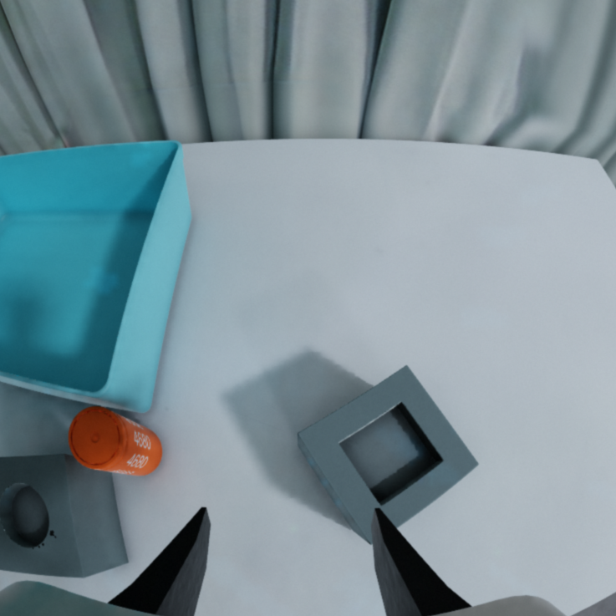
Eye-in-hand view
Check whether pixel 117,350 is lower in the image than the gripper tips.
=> No.
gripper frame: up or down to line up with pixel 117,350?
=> Down.
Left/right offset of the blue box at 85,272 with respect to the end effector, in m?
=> 0.237m to the left.
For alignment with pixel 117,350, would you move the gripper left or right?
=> Left.
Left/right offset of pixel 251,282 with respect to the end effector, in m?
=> 0.044m to the left.
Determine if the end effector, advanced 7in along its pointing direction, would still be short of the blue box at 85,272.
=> Yes.
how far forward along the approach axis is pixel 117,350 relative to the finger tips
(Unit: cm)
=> 13.2cm.
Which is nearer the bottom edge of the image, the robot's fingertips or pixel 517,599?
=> Pixel 517,599.
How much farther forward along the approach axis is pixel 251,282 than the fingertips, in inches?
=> 11.4in.
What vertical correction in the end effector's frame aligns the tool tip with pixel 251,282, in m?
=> 0.021m down.
